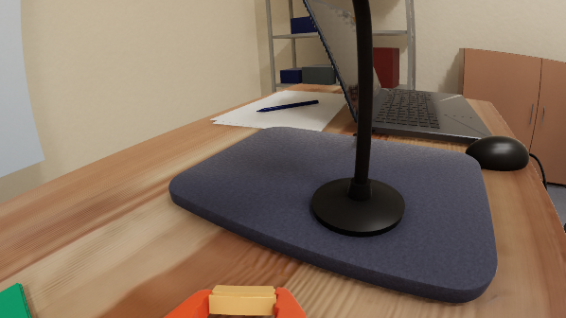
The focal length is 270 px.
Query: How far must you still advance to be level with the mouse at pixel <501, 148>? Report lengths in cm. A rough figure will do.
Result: About 12 cm.
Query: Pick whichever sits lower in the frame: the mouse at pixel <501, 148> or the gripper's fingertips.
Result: The gripper's fingertips.
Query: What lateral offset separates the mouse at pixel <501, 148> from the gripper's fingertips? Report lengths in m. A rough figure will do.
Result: Right: 0.30 m.
